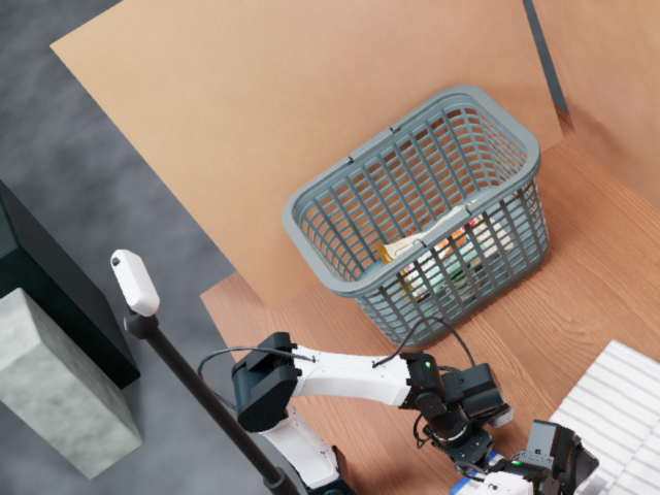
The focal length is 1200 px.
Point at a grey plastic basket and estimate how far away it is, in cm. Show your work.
Pixel: (504, 211)
Opposite edges: (330, 290), (539, 145)
Size in pixels = √((539 − 330)² + (290 − 145)²) = 254 px
Physical size ≈ 42.5 cm
Depth = focal length × physical size / size in pixels = 1200 × 42.5 / 254 = 200.8 cm
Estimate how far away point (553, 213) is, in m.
2.272
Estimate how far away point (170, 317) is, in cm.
360.7
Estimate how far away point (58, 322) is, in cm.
325.2
